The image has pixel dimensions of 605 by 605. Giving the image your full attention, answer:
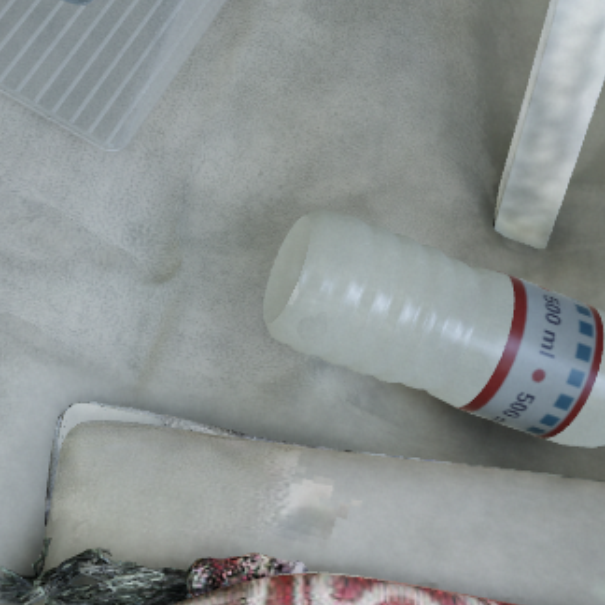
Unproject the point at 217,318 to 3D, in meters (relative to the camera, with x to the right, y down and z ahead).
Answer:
(-0.039, 0.007, 0.651)

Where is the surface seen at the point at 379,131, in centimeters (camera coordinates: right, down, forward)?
(3.9, -8.7, 73.3)

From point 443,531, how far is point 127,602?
12.2 cm

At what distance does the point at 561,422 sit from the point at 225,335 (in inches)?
6.05

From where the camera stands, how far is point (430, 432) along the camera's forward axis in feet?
2.194

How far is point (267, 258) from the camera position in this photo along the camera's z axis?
2.257 feet

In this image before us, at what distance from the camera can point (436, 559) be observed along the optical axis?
21.10 inches

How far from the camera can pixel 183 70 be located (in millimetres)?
732

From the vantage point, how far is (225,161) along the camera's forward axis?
717 mm

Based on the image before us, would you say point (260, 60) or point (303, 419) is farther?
point (260, 60)

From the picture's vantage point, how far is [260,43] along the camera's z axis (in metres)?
0.745

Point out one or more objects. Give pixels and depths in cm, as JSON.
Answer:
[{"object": "water bottle", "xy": [385, 288], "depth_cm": 60.6}]

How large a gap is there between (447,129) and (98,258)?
20.1 centimetres

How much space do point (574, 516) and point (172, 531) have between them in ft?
0.521

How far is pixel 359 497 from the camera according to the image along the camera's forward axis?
556 millimetres

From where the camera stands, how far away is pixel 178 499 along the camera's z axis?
0.553m
